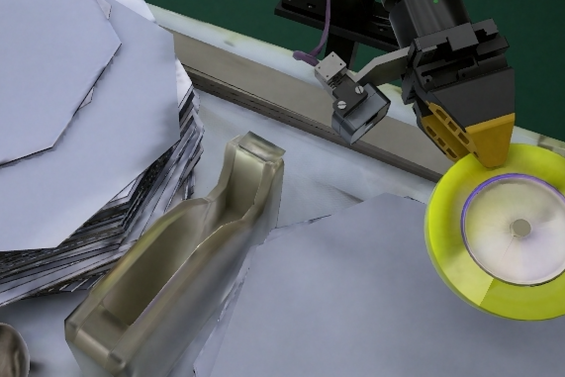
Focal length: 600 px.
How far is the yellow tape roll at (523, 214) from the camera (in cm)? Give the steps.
True size ≈ 12.4 cm
Edge pixels: (519, 143), (519, 320)
Size in pixels = 320 − 143 = 177 px
Depth = focal length × true size / size in pixels = 600 × 12.4 / 177 = 42.0 cm
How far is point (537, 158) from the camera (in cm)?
42.9
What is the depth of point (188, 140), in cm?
62.9
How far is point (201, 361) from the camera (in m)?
0.498
